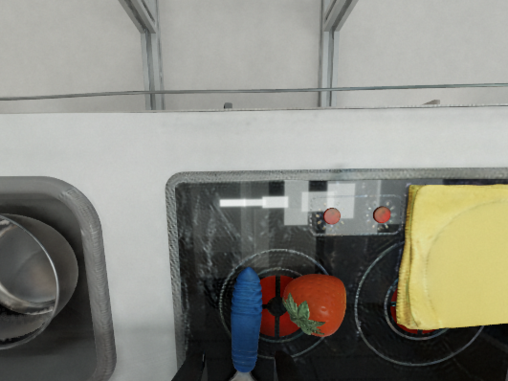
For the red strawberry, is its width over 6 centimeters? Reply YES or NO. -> NO
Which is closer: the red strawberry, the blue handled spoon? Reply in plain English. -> Looking at the red strawberry and the blue handled spoon, what sits nearer the lens is the red strawberry.
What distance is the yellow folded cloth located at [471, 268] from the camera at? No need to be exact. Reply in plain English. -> Along the camera's viewing axis, the yellow folded cloth located at [471, 268] is 18 centimeters out.
